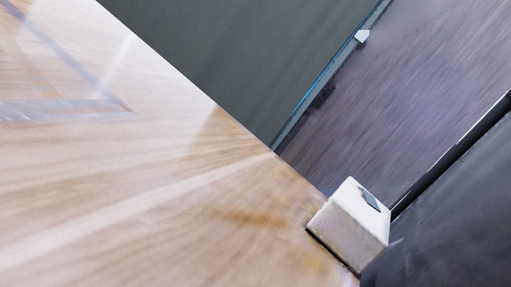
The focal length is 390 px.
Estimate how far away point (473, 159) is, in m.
0.546
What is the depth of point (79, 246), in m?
0.198
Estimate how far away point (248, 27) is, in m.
1.705
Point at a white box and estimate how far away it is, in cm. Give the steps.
Pixel: (358, 227)
Edge pixels: (326, 201), (383, 252)
Apparent size = sqrt((383 - 326)^2 + (252 - 201)^2) = 76 px
Actual size ≈ 7.3 cm
Depth = focal length * actual size / apparent size = 390 * 7.3 / 76 = 37.5 cm
